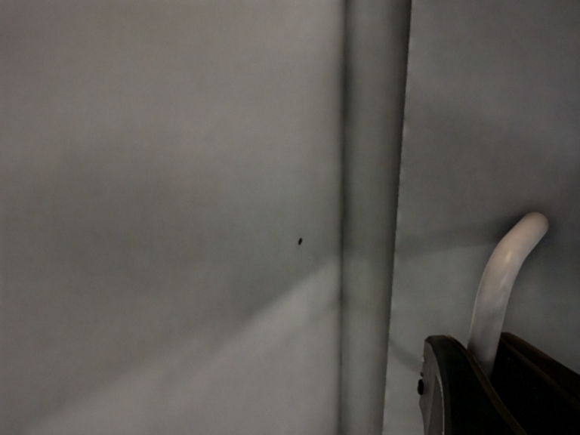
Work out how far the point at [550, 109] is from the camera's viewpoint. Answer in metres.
Around 0.109 metres.
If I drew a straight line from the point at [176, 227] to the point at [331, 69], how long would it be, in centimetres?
Around 6.6 centimetres.
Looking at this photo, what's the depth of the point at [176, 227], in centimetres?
Around 10.9 centimetres.
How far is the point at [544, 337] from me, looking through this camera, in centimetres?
Around 12.9 centimetres.
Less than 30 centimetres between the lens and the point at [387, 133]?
Yes.
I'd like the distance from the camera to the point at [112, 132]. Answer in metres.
Around 0.091 metres.
